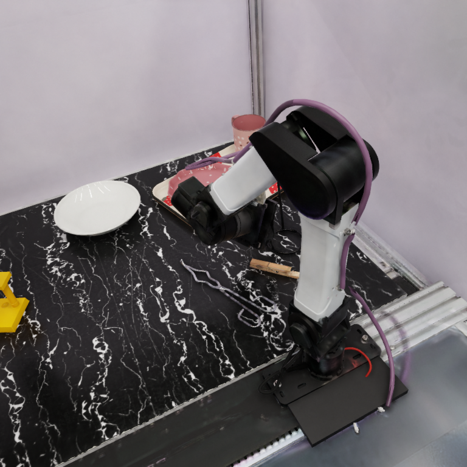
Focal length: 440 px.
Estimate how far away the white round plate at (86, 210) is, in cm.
102.8
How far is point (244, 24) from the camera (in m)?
1.205
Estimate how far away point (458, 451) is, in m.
0.637
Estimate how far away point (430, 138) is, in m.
0.808
